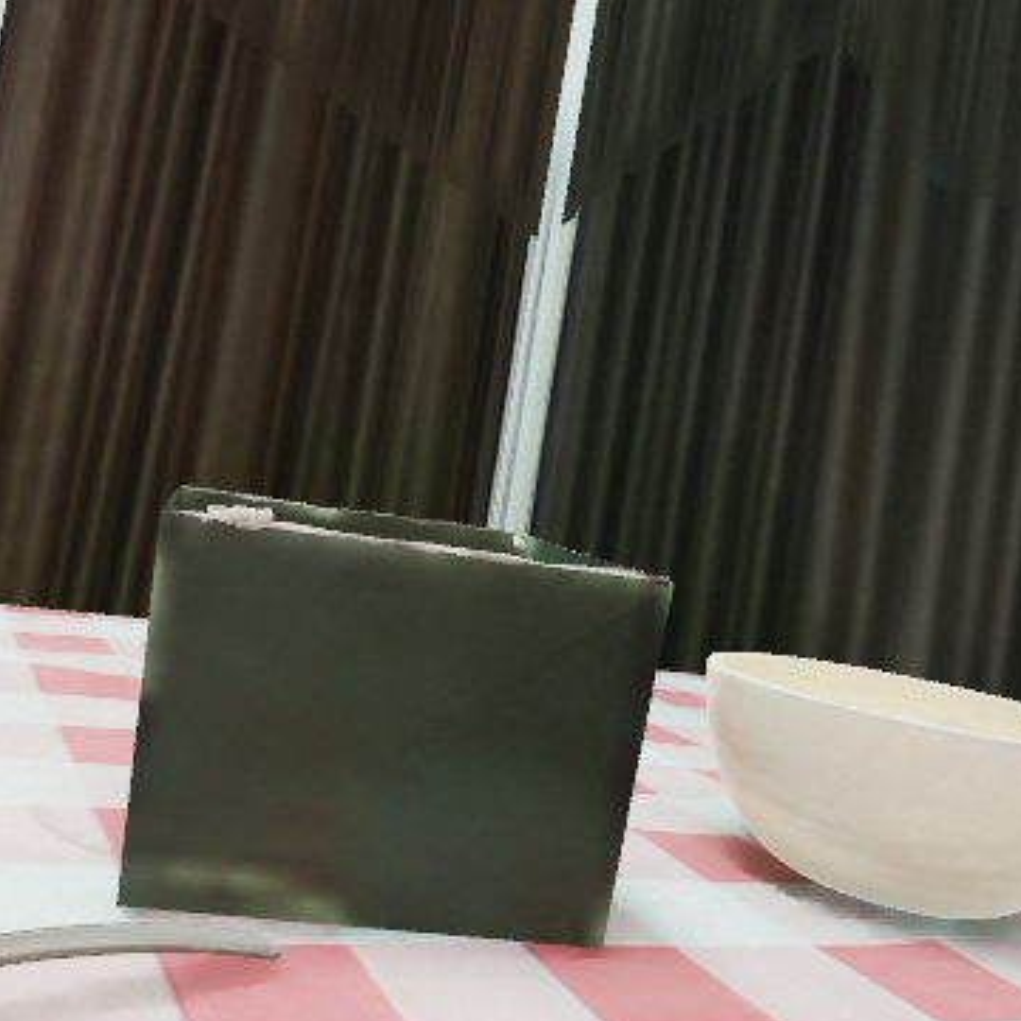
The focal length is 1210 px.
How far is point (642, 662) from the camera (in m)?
0.266
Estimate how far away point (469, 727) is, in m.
0.258
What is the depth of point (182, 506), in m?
0.347
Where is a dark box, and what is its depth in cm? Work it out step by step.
Pixel: (404, 801)
Edges: (139, 694), (640, 751)
Span in the image = sqrt((640 - 139)**2 + (751 - 694)**2) = 504 px
True span ~ 10.8 cm
Depth = focal length * true span / span in the image = 1210 * 10.8 / 504 = 25.9 cm
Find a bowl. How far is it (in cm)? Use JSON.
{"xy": [835, 795], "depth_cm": 31.3}
